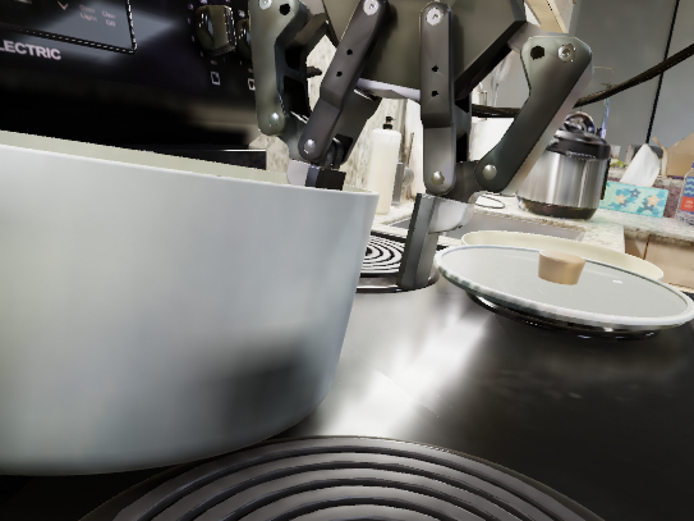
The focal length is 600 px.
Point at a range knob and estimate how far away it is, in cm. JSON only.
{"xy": [208, 17], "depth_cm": 64.4}
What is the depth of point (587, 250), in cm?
99.6
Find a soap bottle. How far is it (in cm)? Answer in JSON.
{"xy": [384, 138], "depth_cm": 127.9}
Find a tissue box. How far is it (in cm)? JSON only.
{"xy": [624, 193], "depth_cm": 205.7}
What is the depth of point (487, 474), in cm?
25.2
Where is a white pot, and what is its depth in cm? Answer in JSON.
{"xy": [35, 274], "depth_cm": 17.4}
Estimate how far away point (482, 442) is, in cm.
30.3
